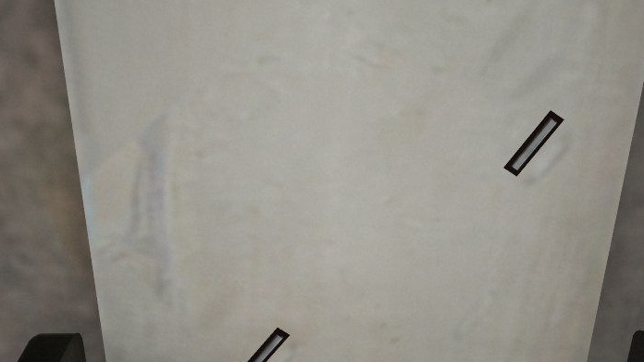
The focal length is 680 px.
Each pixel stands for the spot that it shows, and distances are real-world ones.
Between pixel column 510, row 23 and pixel column 489, row 282, the distance is 0.04 meters.
The depth at pixel column 374, row 349 is 0.11 meters.
From the lens, pixel column 122, row 193 is about 0.10 meters away.
The range from the camera to pixel column 427, row 163 is 0.09 meters.
The distance between the lens and pixel column 402, row 53 is 0.09 meters.
